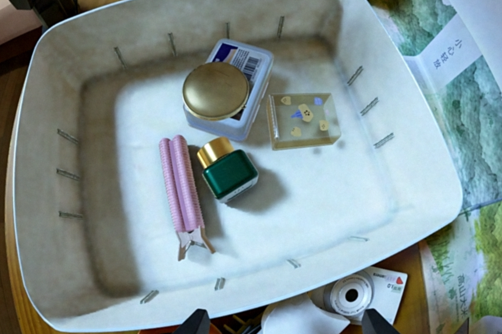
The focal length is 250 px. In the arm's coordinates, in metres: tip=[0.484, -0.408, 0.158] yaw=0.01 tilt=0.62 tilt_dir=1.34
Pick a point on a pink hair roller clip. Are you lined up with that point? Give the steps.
Pink hair roller clip: pixel (185, 203)
Where the gripper would land if lowered vertically: (262, 275)
Error right in the picture ≈ -0.064 m
Error up in the picture ≈ 0.060 m
Picture right, in the arm's axes = (cos(yaw), sin(yaw)) = (cos(0.01), sin(0.01)) = (1.000, 0.010)
Picture up, in the arm's axes = (-sin(yaw), cos(yaw)) = (-0.010, 1.000)
Move = error right · picture right + error up · picture up = -0.064 · (1.000, 0.010) + 0.060 · (-0.010, 1.000) = (-0.065, 0.059) m
Target = tip + move = (0.484, -0.408) + (-0.065, 0.059) = (0.419, -0.349) m
Length of the move = √((-0.065)² + 0.059²) = 0.088 m
Lined up (within 0.02 m)? 0.088 ≥ 0.02, so no
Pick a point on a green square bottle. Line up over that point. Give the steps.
Green square bottle: pixel (228, 169)
Where the gripper would land if lowered vertically: (262, 275)
Error right in the picture ≈ -0.030 m
Error up in the picture ≈ 0.085 m
Picture right, in the arm's axes = (cos(yaw), sin(yaw)) = (cos(0.01), sin(0.01)) = (1.000, 0.010)
Picture up, in the arm's axes = (-sin(yaw), cos(yaw)) = (-0.010, 1.000)
Move = error right · picture right + error up · picture up = -0.030 · (1.000, 0.010) + 0.085 · (-0.010, 1.000) = (-0.031, 0.085) m
Target = tip + move = (0.484, -0.408) + (-0.031, 0.085) = (0.453, -0.323) m
Length of the move = √((-0.031)² + 0.085²) = 0.090 m
Already lined up (within 0.02 m)? 0.090 ≥ 0.02, so no
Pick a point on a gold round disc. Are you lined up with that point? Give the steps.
Gold round disc: pixel (211, 96)
Where the gripper would land if lowered vertically: (262, 275)
Error right in the picture ≈ -0.048 m
Error up in the picture ≈ 0.140 m
Picture right, in the arm's axes = (cos(yaw), sin(yaw)) = (cos(0.01), sin(0.01)) = (1.000, 0.010)
Picture up, in the arm's axes = (-sin(yaw), cos(yaw)) = (-0.010, 1.000)
Move = error right · picture right + error up · picture up = -0.048 · (1.000, 0.010) + 0.140 · (-0.010, 1.000) = (-0.049, 0.140) m
Target = tip + move = (0.484, -0.408) + (-0.049, 0.140) = (0.435, -0.268) m
Length of the move = √((-0.049)² + 0.140²) = 0.148 m
Lined up (within 0.02 m)? 0.148 ≥ 0.02, so no
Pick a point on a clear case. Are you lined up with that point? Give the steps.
Clear case: pixel (305, 119)
Where the gripper would land if lowered vertically: (262, 275)
Error right in the picture ≈ 0.032 m
Error up in the picture ≈ 0.137 m
Picture right, in the arm's axes = (cos(yaw), sin(yaw)) = (cos(0.01), sin(0.01)) = (1.000, 0.010)
Picture up, in the arm's axes = (-sin(yaw), cos(yaw)) = (-0.010, 1.000)
Move = error right · picture right + error up · picture up = 0.032 · (1.000, 0.010) + 0.137 · (-0.010, 1.000) = (0.031, 0.137) m
Target = tip + move = (0.484, -0.408) + (0.031, 0.137) = (0.515, -0.271) m
Length of the move = √(0.031² + 0.137²) = 0.140 m
Lined up (within 0.02 m)? 0.140 ≥ 0.02, so no
